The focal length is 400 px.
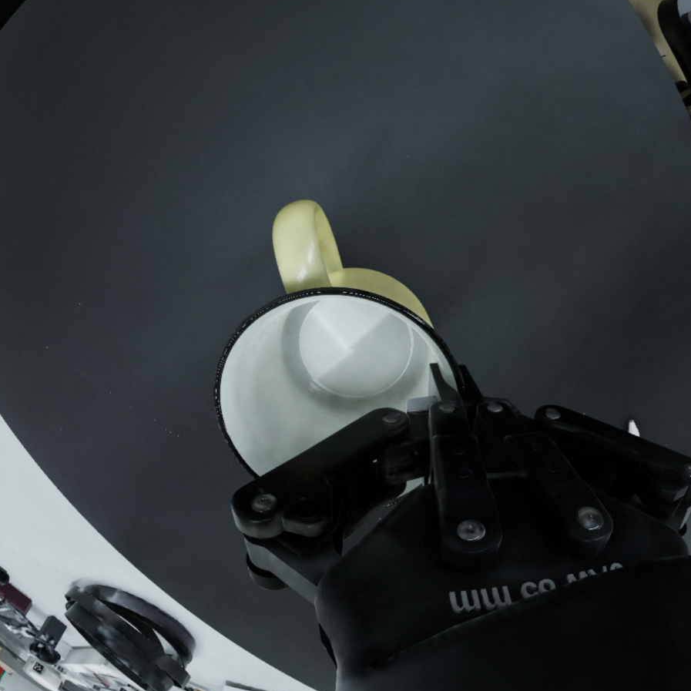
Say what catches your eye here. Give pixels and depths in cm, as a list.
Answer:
- black coiled band (148, 673): 36.9 cm

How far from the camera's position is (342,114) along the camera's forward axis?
8.76 inches

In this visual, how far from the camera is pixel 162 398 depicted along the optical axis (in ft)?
0.974

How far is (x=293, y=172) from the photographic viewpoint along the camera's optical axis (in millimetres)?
237

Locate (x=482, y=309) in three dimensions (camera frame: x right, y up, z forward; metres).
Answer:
(0.092, 0.024, 0.260)

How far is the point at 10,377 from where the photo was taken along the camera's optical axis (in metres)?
0.303

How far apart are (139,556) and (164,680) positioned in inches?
8.99

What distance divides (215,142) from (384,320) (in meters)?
0.160

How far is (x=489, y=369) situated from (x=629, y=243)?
0.472 ft

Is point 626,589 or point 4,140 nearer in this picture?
point 626,589

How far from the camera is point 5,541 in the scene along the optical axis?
448 mm

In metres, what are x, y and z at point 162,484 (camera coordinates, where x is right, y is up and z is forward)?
(-0.168, -0.127, 0.329)

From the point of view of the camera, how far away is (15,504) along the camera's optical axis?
1.330 ft

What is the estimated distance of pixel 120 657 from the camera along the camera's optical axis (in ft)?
1.179

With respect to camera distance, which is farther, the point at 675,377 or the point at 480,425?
the point at 675,377

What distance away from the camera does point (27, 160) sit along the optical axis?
0.768 feet

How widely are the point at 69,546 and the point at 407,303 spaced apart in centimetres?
56.8

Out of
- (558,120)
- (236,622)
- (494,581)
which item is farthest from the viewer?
(236,622)
